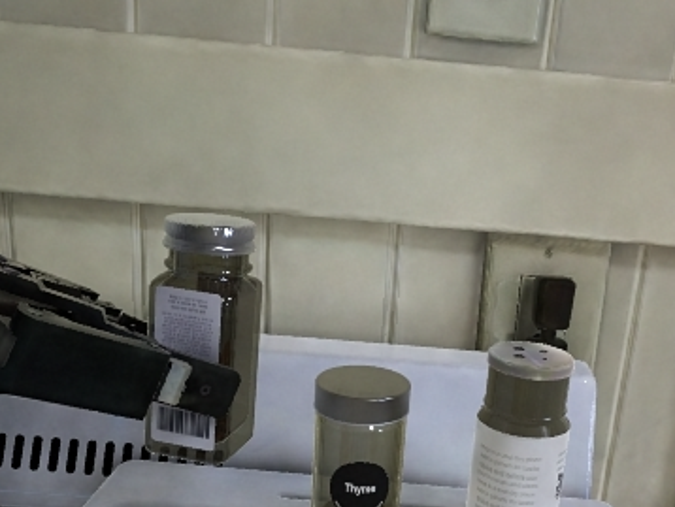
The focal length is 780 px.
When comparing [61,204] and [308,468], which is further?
[61,204]

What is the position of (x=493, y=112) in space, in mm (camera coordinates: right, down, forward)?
(95, -85, 473)

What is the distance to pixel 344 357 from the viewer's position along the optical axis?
48.0cm

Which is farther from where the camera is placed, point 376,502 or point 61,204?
point 61,204

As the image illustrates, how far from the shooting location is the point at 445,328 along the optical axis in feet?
1.72

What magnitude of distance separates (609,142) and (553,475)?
227 mm

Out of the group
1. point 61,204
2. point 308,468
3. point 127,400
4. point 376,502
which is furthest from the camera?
point 61,204

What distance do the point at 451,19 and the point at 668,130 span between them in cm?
14.8

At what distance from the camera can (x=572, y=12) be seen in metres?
0.47

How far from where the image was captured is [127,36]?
1.569 feet

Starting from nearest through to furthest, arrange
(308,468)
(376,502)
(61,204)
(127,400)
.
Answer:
(127,400), (376,502), (308,468), (61,204)

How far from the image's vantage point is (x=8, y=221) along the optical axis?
0.53m

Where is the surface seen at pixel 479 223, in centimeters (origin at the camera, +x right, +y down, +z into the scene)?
(9.0, -1.9, 48.8)

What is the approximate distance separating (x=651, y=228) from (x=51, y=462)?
0.40 metres

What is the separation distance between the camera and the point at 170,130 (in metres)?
0.49

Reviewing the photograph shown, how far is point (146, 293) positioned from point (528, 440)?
29.8 centimetres

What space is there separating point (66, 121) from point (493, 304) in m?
0.29

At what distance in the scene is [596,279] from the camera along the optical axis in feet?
1.66

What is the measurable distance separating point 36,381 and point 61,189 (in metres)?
0.26

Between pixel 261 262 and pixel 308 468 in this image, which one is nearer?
pixel 308 468

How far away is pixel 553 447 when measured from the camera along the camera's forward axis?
33.2cm

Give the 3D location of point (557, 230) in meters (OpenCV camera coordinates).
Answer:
(0.139, -0.014, 0.486)

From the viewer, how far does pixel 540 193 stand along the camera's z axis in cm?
48.1
